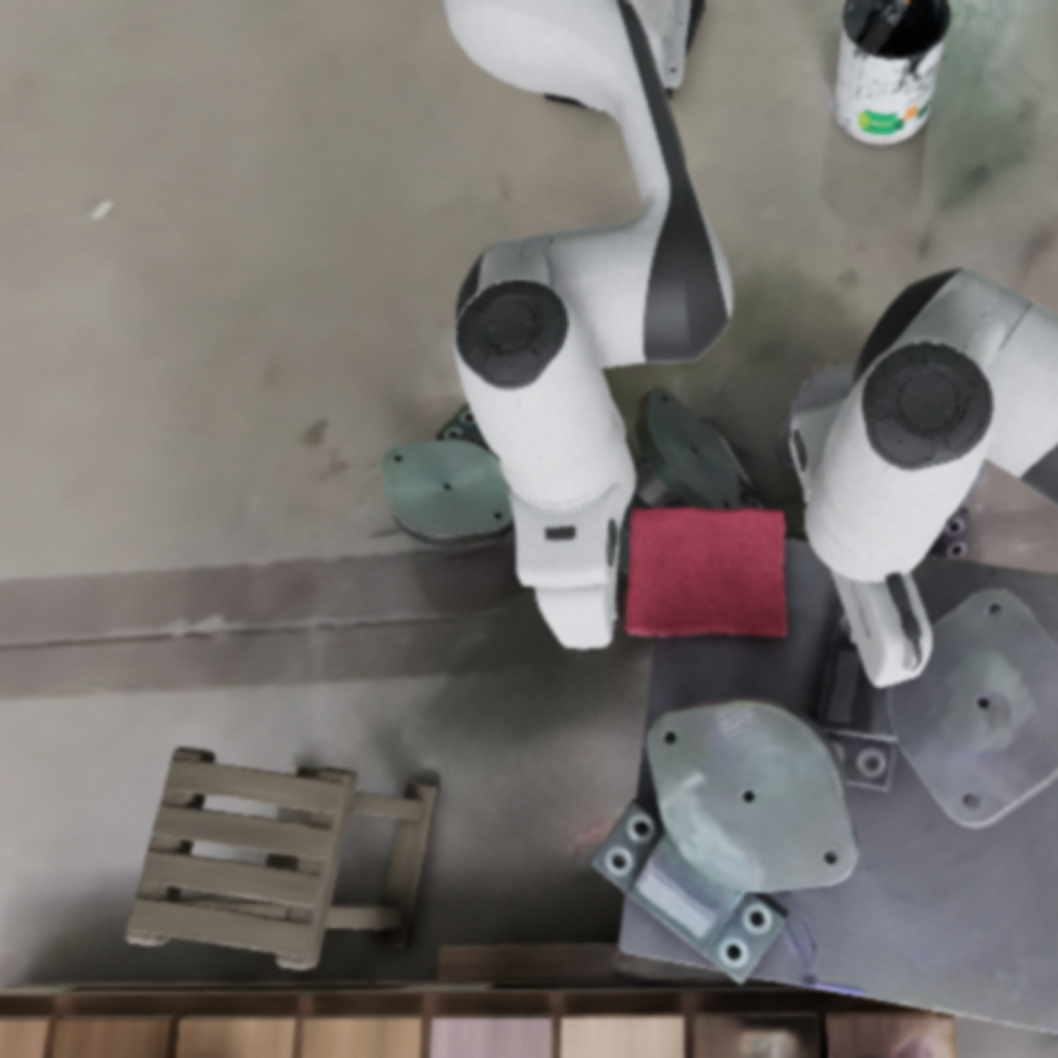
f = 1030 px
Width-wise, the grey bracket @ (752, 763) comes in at 155 mm.
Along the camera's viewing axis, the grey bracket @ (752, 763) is 746 mm out.
